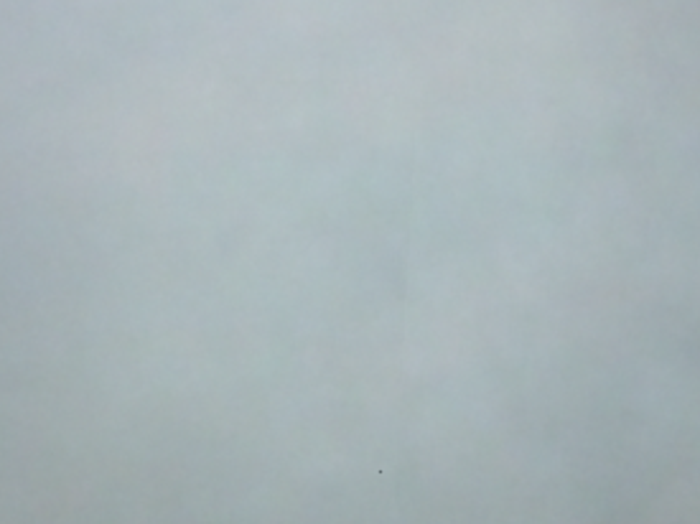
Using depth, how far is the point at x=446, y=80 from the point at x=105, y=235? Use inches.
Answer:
7.2
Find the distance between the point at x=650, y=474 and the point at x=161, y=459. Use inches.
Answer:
10.4
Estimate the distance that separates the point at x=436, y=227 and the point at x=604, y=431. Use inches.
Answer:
5.8
